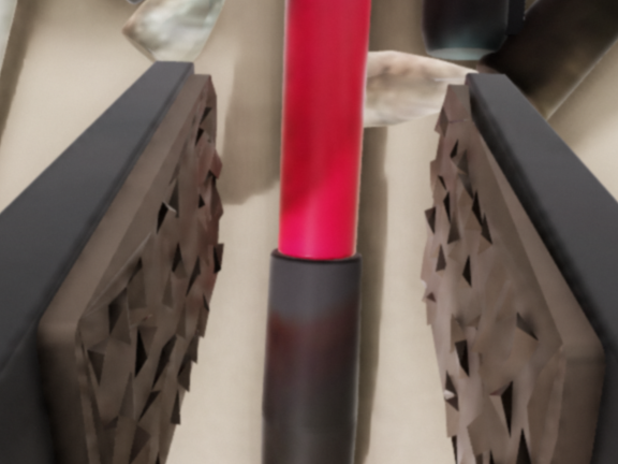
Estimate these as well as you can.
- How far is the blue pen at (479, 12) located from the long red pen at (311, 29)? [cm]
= 2.0
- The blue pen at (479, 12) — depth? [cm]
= 8.5
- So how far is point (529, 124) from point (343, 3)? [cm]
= 2.8
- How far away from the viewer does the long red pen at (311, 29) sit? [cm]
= 8.1
